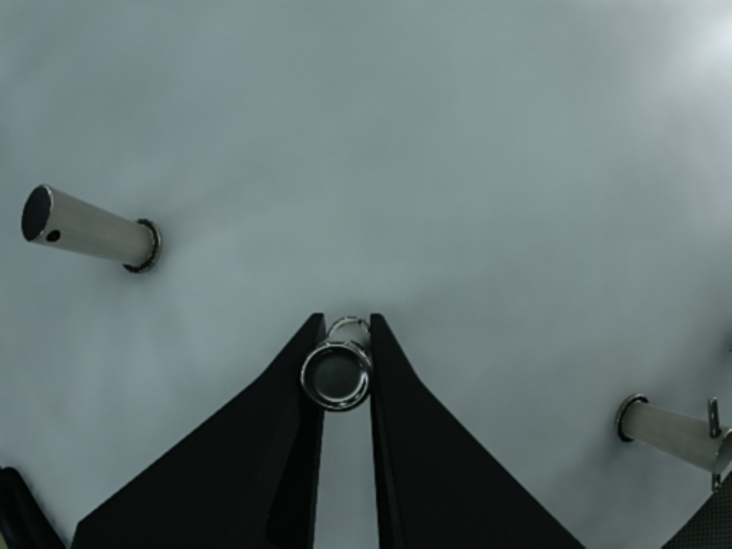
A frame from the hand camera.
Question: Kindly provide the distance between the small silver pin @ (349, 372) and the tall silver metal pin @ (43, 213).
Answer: About 10.1 centimeters.

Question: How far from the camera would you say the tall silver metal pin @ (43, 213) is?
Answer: Close to 6.7 centimeters.

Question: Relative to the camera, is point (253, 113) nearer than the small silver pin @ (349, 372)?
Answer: no

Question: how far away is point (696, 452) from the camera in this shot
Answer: The depth is 6.9 centimeters.

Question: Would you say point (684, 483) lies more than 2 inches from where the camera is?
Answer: yes

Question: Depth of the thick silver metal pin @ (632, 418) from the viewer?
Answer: Approximately 11.3 centimeters.

